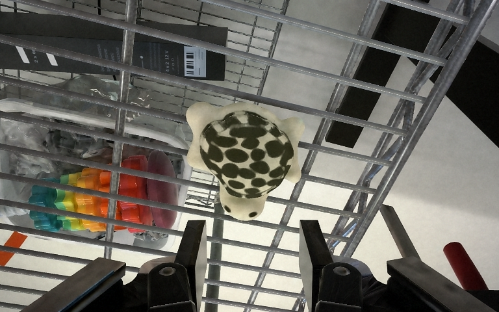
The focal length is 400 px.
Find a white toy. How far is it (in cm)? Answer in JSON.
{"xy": [234, 150], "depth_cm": 18.3}
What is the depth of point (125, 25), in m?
0.18
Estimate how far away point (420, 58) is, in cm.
18.8
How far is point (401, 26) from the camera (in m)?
0.74
